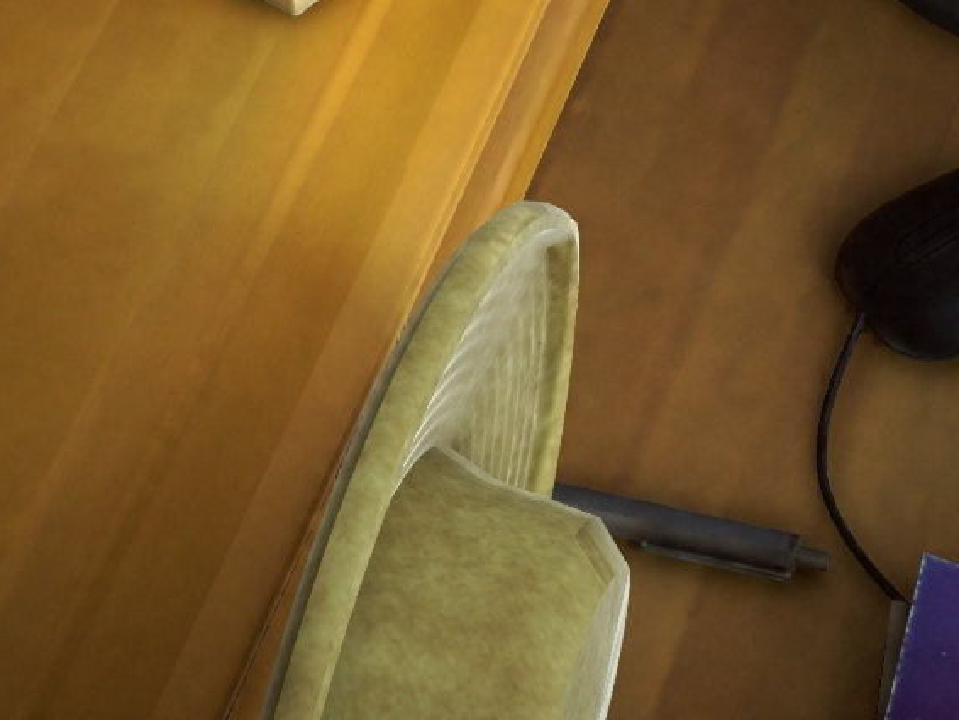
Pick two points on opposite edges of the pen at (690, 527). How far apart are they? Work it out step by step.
Actual size ≈ 1.4 cm
Endpoints: (683, 558), (694, 511)
Size in pixels = √((694 − 683)² + (558 − 511)²) = 48 px
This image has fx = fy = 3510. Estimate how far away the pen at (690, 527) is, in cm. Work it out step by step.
Distance from the camera = focal length × actual size ÷ size in pixels = 3510 × 1.4 ÷ 48 = 102.4 cm
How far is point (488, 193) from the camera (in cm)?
65.1
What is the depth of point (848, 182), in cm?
113.4
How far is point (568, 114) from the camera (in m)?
1.16
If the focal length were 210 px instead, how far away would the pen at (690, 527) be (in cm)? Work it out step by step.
Distance from the camera = focal length × actual size ÷ size in pixels = 210 × 1.4 ÷ 48 = 6.1 cm
